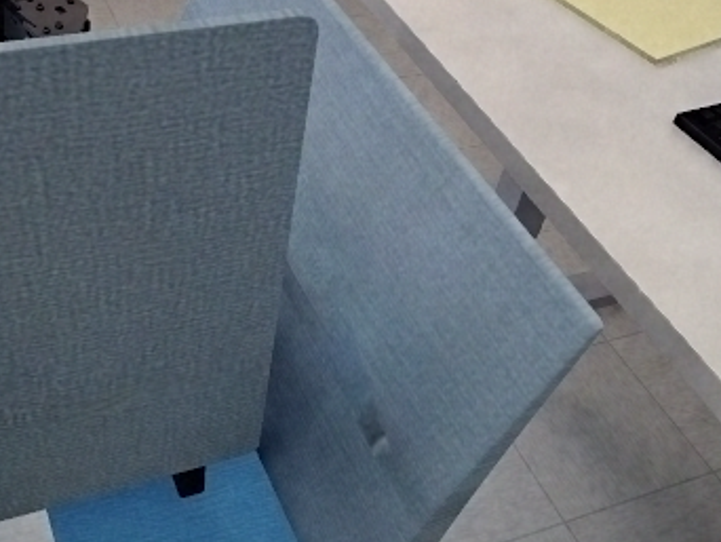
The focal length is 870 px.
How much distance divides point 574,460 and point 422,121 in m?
0.97

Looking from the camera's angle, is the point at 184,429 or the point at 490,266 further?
the point at 184,429

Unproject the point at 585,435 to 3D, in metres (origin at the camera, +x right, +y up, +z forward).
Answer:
(0.383, -0.284, 1.522)

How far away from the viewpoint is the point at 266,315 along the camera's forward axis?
0.61 m

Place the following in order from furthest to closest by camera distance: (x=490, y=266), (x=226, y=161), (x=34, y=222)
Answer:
(x=490, y=266) → (x=226, y=161) → (x=34, y=222)

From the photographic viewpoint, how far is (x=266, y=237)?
1.822ft

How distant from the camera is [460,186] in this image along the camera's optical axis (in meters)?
0.63

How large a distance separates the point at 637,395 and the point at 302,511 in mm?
1015

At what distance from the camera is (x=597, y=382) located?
1.62m

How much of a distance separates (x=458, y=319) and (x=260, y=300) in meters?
0.14

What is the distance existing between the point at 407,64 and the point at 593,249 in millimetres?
1646

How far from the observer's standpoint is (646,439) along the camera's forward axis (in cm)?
153.9

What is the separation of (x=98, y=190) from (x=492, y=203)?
268 millimetres

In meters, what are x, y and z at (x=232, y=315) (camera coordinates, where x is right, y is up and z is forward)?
(-0.088, -0.031, 0.594)

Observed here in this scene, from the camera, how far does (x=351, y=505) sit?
0.70m

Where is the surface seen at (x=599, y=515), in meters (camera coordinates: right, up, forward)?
(0.380, -0.392, 1.409)

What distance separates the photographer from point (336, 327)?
0.72 meters

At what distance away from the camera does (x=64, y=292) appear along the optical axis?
0.51 meters

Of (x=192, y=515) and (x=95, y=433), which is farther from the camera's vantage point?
(x=192, y=515)

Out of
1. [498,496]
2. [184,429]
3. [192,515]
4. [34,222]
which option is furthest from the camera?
[498,496]

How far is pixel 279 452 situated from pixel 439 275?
0.26 m

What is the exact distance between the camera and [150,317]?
1.835 feet

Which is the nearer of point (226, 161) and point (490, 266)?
point (226, 161)
